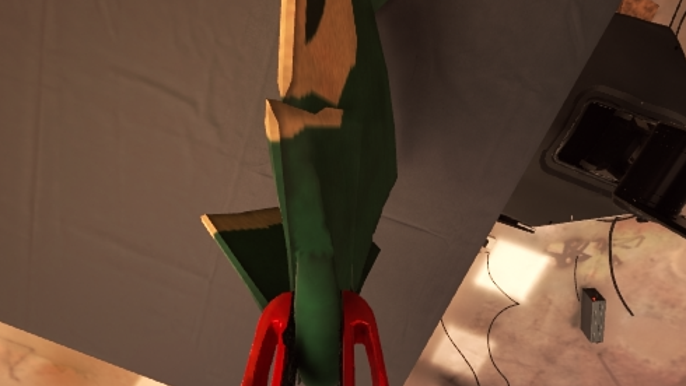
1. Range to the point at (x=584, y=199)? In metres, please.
1.199 metres
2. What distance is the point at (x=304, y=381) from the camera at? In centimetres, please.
10.2 centimetres
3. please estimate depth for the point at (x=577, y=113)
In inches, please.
43.8 inches
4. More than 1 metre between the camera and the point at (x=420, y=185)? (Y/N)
N
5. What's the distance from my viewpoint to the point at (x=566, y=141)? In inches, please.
44.8 inches
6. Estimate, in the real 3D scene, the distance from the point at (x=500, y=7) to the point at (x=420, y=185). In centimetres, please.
28.1 centimetres
